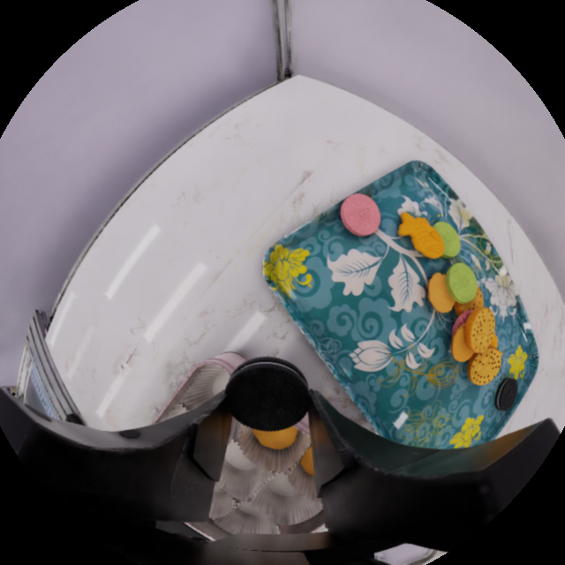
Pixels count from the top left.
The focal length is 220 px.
Measured from the camera, the bright orange fish cookie at <429, 247> is 7.5 in away.
Point <181, 342> has a depth from the camera of 8.1 in.
The z-distance from the camera to point <128, 421> is 7.3 in.
Judging by eye, the pink cookie at <361, 212> is 8.0 in from the camera.
Judging by eye, the white paper cup at <267, 495> is 6.1 in from the camera.
Along the camera's viewing axis, point <305, 179> is 9.3 in out.
Relative to the camera, point <239, 455> sits at a depth of 6.9 in.
When point <335, 422> and point <418, 251> are compared by camera distance, the farther is point <418, 251>.
